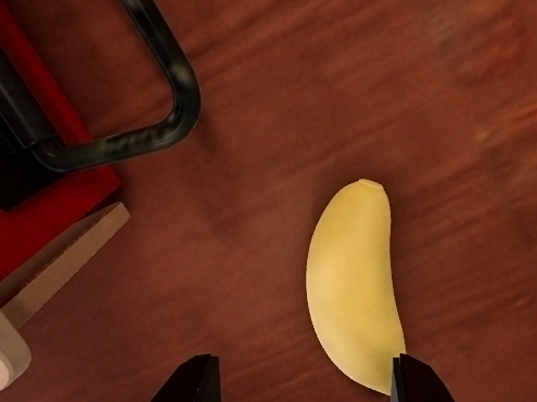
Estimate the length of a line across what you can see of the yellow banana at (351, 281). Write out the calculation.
Physical size ≈ 7.6 cm
Opposite edges: (341, 189), (363, 385)
Apparent size = √((363 − 341)² + (385 − 189)²) = 197 px
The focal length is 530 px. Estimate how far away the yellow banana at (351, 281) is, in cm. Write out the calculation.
Depth = focal length × physical size ÷ apparent size = 530 × 7.6 ÷ 197 = 20.4 cm
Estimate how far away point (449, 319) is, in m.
0.225
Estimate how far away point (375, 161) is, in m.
0.205
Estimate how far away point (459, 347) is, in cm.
23.0
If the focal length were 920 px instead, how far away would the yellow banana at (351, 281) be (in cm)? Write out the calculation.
Depth = focal length × physical size ÷ apparent size = 920 × 7.6 ÷ 197 = 35.5 cm
